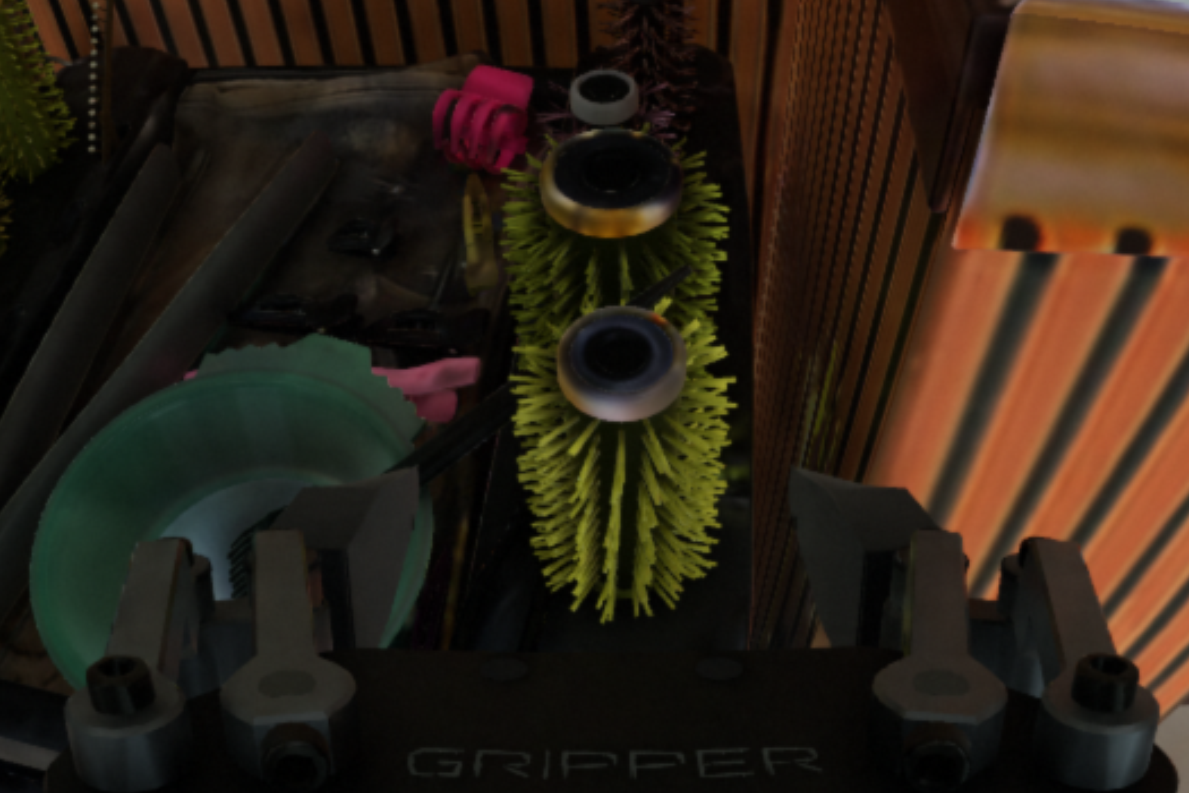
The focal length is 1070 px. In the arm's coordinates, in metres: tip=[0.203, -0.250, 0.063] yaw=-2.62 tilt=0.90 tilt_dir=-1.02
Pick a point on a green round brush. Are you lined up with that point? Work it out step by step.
Green round brush: at (617, 352)
Going straight down, the gripper lands at: (612, 725)
Gap right in the picture ≈ 0.003 m
Gap up in the picture ≈ 0.057 m
Picture right, in the arm's axes = (cos(yaw), sin(yaw)) = (cos(-2.62), sin(-2.62)) = (-0.867, -0.498)
Picture up, in the arm's axes = (-sin(yaw), cos(yaw)) = (0.498, -0.867)
Move = gap right * picture right + gap up * picture up = 0.003 * (-0.867, -0.498) + 0.057 * (0.498, -0.867) = (0.026, -0.051) m
New position = tip + move = (0.203, -0.250) + (0.026, -0.051) = (0.229, -0.301) m
Length of the move = sqrt(0.026^2 + (-0.051)^2) = 0.057 m
Lined up (within 0.02 m)? 0.057 >= 0.02, so no
